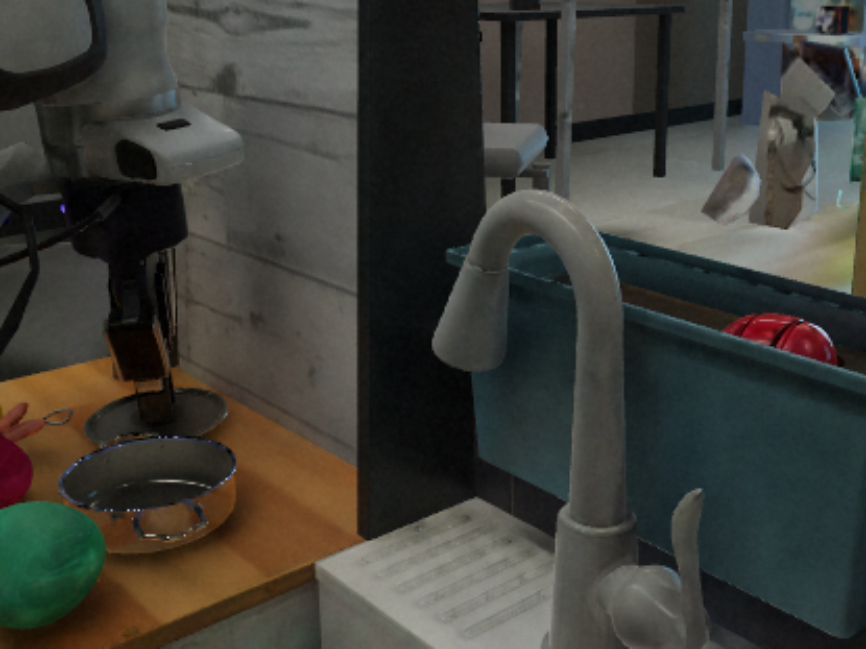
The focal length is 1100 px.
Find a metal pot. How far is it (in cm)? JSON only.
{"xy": [142, 499], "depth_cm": 66.9}
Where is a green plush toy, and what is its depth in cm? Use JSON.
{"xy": [32, 589], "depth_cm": 51.6}
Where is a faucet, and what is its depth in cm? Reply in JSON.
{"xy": [472, 328], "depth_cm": 53.2}
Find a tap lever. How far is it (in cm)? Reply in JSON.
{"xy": [689, 514], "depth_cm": 45.3}
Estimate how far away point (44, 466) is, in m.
0.718
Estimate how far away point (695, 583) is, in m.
0.459
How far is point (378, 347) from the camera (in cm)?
60.4
